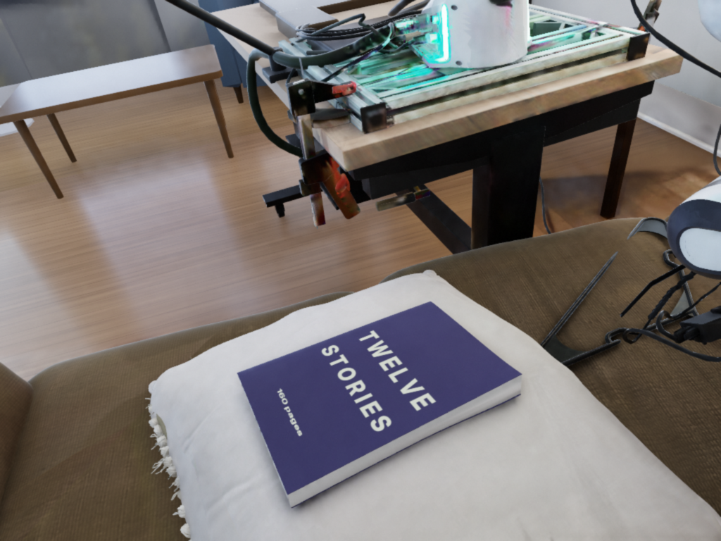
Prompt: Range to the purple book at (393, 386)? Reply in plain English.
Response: The purple book at (393, 386) is at a depth of 466 mm.

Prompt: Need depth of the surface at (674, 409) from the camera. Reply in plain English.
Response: The surface at (674, 409) lies at roughly 608 mm from the camera.

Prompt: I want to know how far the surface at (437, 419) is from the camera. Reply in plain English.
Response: From where the picture was taken, the surface at (437, 419) is about 428 mm away.

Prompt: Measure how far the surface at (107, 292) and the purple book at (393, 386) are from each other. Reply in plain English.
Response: The estimated distance from the purple book at (393, 386) to the surface at (107, 292) is 1557 mm.

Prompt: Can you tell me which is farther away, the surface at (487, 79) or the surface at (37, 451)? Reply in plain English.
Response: Of the surface at (487, 79) and the surface at (37, 451), the more remote from the camera is the surface at (487, 79).

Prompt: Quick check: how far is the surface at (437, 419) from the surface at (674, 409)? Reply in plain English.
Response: Taking depth into account, the surface at (437, 419) and the surface at (674, 409) are 363 mm apart.

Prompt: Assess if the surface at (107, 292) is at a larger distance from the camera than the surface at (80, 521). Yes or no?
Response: yes

